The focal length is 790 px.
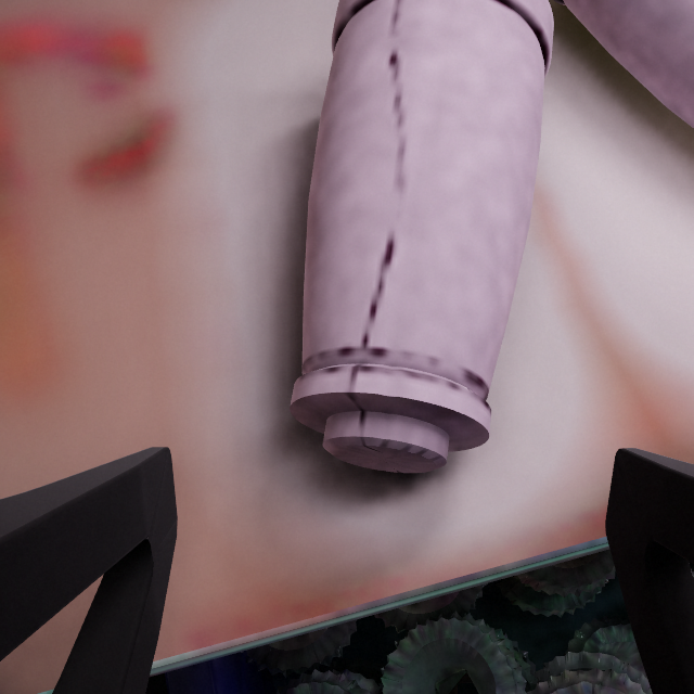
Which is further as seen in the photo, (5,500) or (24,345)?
(24,345)

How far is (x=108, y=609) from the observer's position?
98mm

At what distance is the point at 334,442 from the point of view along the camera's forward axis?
0.145 meters

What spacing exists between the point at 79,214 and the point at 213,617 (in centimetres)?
10.5

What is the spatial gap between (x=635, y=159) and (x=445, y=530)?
10.8cm

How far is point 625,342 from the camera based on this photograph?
0.178 meters

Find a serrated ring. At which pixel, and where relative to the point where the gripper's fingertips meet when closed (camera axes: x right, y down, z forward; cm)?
(463, 646), offset (4.7, 11.6, 24.5)

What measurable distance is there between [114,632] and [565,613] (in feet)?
1.245

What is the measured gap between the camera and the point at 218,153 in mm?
206

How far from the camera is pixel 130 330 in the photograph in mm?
183

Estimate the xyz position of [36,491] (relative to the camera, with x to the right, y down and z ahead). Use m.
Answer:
(-0.031, 0.015, 0.080)

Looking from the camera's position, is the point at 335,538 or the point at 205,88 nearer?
the point at 335,538

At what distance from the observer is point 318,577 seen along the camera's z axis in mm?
157

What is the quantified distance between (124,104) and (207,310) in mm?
70

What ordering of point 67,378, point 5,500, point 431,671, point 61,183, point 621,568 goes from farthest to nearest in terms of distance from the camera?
point 431,671
point 61,183
point 67,378
point 621,568
point 5,500

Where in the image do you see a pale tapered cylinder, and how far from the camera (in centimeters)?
(399, 149), 14.8 centimeters

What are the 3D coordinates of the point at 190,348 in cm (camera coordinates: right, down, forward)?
(-3.6, 0.0, 18.1)

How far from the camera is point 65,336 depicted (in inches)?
7.21

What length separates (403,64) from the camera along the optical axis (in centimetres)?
15.4
